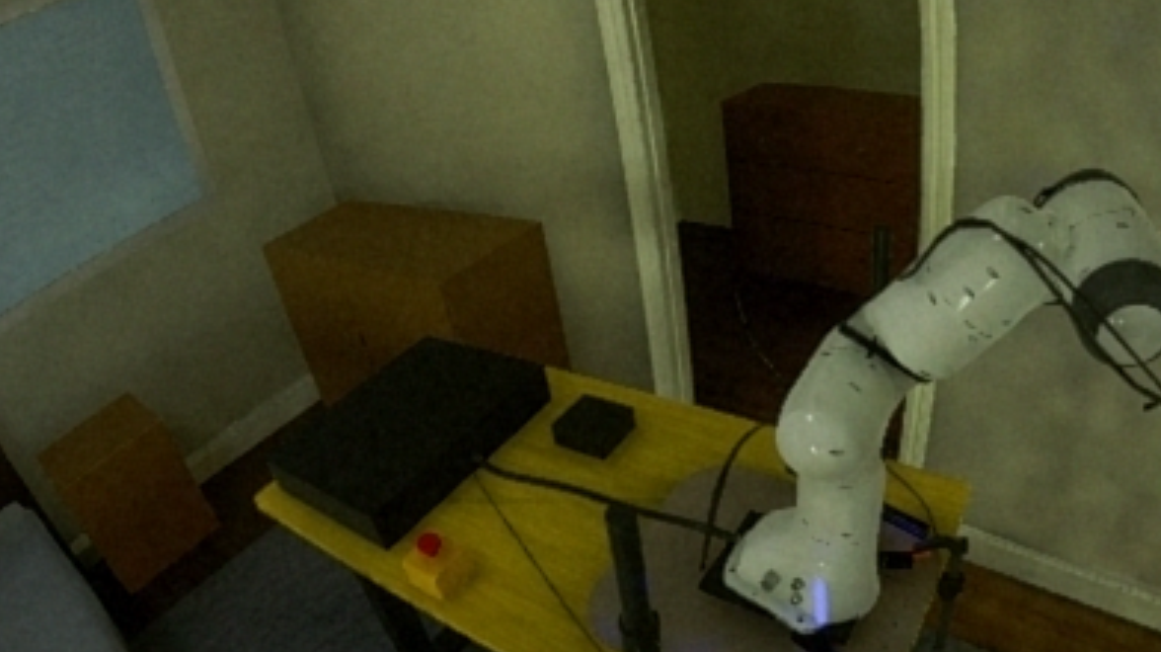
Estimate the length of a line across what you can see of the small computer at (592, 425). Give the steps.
True size ≈ 13.2 cm
Edge pixels: (560, 415), (627, 437)
Size in pixels = √((627 - 560)² + (437 - 415)²) = 71 px
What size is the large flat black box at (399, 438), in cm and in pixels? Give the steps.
True size ≈ 49.2 cm
Edge pixels: (317, 512), (496, 352)
Size in pixels = √((496 - 317)² + (512 - 352)²) = 240 px
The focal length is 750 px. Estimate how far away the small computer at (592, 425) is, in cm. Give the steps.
Depth = focal length · true size / size in pixels = 750 · 13.2 / 71 = 139.4 cm
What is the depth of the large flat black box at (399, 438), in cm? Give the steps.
Depth = focal length · true size / size in pixels = 750 · 49.2 / 240 = 153.8 cm
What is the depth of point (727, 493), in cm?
121.4
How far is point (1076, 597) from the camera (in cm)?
169.2
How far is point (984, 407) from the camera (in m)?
1.640
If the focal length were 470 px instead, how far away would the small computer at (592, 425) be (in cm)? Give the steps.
Depth = focal length · true size / size in pixels = 470 · 13.2 / 71 = 87.4 cm
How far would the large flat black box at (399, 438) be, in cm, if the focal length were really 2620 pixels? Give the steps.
Depth = focal length · true size / size in pixels = 2620 · 49.2 / 240 = 537.1 cm
